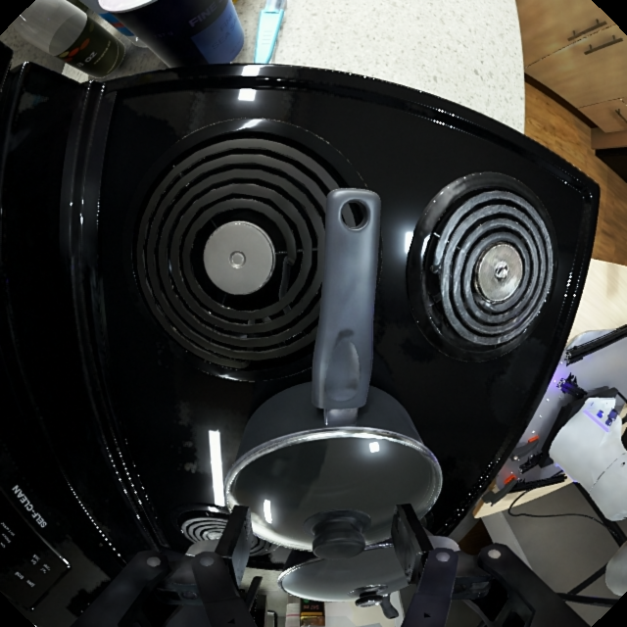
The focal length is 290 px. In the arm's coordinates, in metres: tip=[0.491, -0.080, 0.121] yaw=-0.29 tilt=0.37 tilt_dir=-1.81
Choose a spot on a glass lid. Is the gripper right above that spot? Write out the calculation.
Glass lid: pixel (335, 506)
Spot straight below the gripper: (318, 430)
Gap right in the picture ≈ 0.014 m
Gap up in the picture ≈ -0.064 m
Picture right, in the arm's axes = (cos(yaw), sin(yaw)) = (cos(-0.29), sin(-0.29)) = (0.958, -0.286)
Picture up, in the arm's axes = (-sin(yaw), cos(yaw)) = (0.286, 0.958)
Move = gap right · picture right + gap up · picture up = 0.014 · (0.958, -0.286) + (-0.064) · (0.286, 0.958) = (-0.005, -0.065) m
Target = tip + move = (0.491, -0.080) + (-0.005, -0.065) = (0.486, -0.145) m
Length of the move = √((-0.005)² + (-0.065)²) = 0.065 m
Lined up (within 0.02 m)? 0.065 ≥ 0.02, so no
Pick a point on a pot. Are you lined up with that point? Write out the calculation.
Pot: pixel (343, 327)
Spot straight below the gripper: (318, 430)
Gap right in the picture ≈ 0.013 m
Gap up in the picture ≈ 0.075 m
Picture right, in the arm's axes = (cos(yaw), sin(yaw)) = (cos(-0.29), sin(-0.29)) = (0.958, -0.286)
Picture up, in the arm's axes = (-sin(yaw), cos(yaw)) = (0.286, 0.958)
Move = gap right · picture right + gap up · picture up = 0.013 · (0.958, -0.286) + 0.075 · (0.286, 0.958) = (0.034, 0.068) m
Target = tip + move = (0.491, -0.080) + (0.034, 0.068) = (0.525, -0.012) m
Length of the move = √(0.034² + 0.068²) = 0.076 m
Lined up (within 0.02 m)? 0.076 ≥ 0.02, so no
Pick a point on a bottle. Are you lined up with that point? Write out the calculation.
Bottle: pixel (107, 60)
Spot straight below the gripper: (318, 430)
Gap right in the picture ≈ -0.228 m
Gap up in the picture ≈ 0.342 m
Picture right, in the arm's axes = (cos(yaw), sin(yaw)) = (cos(-0.29), sin(-0.29)) = (0.958, -0.286)
Picture up, in the arm's axes = (-sin(yaw), cos(yaw)) = (0.286, 0.958)
Move = gap right · picture right + gap up · picture up = -0.228 · (0.958, -0.286) + 0.342 · (0.286, 0.958) = (-0.121, 0.393) m
Target = tip + move = (0.491, -0.080) + (-0.121, 0.393) = (0.370, 0.313) m
Length of the move = √((-0.121)² + 0.393²) = 0.411 m
Lined up (within 0.02 m)? 0.411 ≥ 0.02, so no
